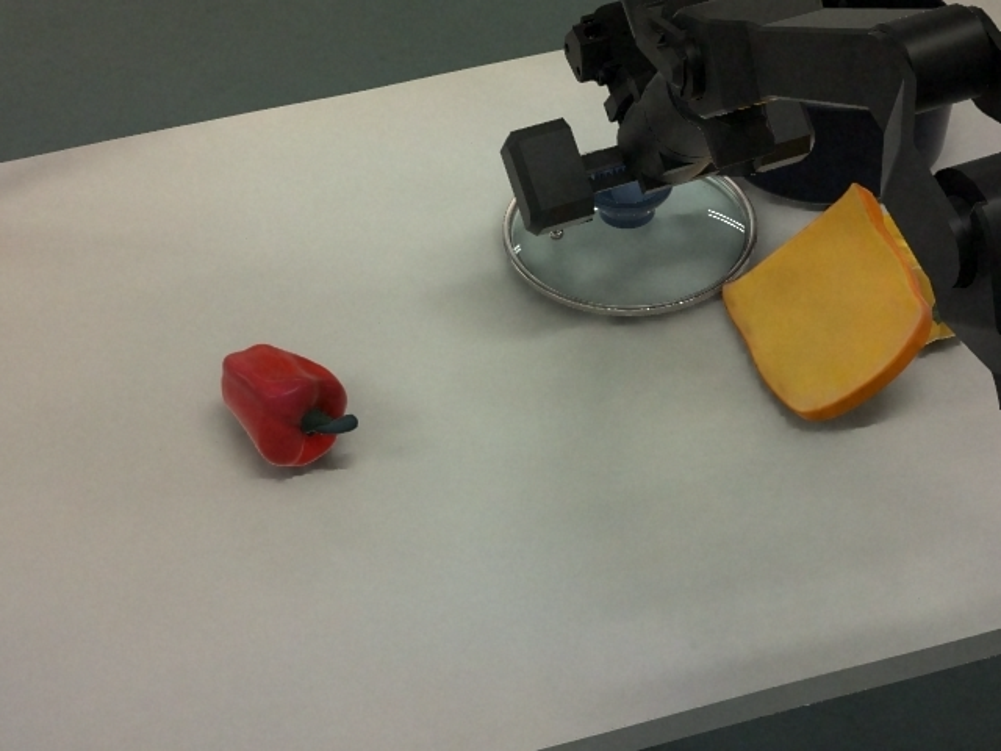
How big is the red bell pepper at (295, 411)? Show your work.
Physical size ≈ 7.8 cm
Endpoints: (250, 347), (325, 453)
Size in the image = √((325 - 250)² + (453 - 347)²) = 130 px
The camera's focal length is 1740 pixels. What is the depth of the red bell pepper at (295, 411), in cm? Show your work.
Distance from the camera = focal length × physical size / size in the image = 1740 × 7.8 / 130 = 104.4 cm
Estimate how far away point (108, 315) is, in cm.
115.2
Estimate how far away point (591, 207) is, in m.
1.031
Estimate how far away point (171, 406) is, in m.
1.088
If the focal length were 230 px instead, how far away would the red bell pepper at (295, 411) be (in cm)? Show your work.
Distance from the camera = focal length × physical size / size in the image = 230 × 7.8 / 130 = 13.8 cm
